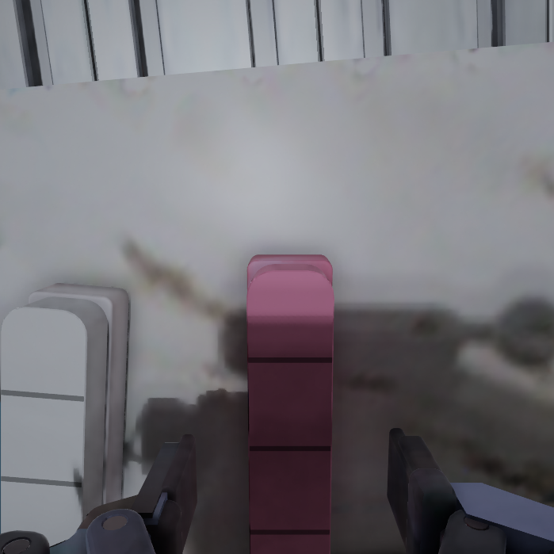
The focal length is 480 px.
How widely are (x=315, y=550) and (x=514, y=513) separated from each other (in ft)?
0.30

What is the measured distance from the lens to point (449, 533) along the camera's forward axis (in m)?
0.10

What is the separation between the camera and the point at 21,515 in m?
0.17

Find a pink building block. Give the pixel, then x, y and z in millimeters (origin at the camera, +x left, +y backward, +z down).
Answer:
(302, 334), at (-9, -162, 19)

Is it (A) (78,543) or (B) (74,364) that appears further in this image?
(B) (74,364)

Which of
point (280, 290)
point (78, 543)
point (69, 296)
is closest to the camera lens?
point (78, 543)

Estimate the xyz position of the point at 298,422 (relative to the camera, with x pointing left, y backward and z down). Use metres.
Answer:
(-0.007, -0.167, 0.050)

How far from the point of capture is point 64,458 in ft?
0.56

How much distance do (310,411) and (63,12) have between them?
178mm

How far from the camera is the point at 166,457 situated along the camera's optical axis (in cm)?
13.7

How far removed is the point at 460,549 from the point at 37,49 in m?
0.23

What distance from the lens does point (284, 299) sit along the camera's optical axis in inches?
6.33

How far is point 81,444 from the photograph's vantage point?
169 mm

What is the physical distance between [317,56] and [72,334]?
13.8 cm

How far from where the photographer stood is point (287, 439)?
0.550ft

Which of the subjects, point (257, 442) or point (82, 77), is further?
point (82, 77)

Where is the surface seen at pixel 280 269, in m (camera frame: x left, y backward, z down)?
(-0.001, -0.164, -0.003)

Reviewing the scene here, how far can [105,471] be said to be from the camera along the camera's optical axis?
0.627 feet
